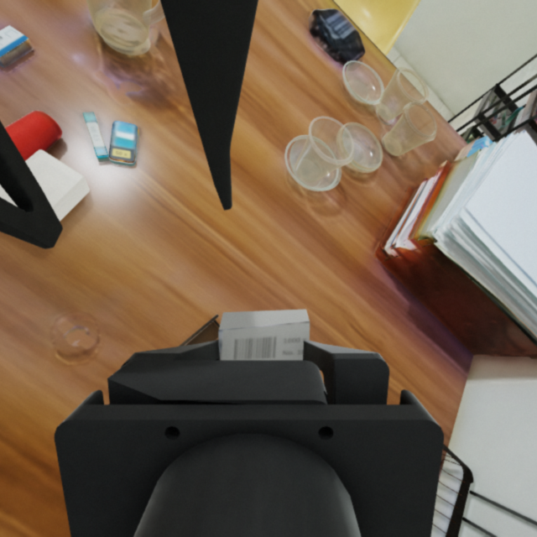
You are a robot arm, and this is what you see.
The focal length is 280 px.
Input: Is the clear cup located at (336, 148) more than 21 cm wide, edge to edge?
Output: No
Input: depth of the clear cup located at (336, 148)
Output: 51.6 cm
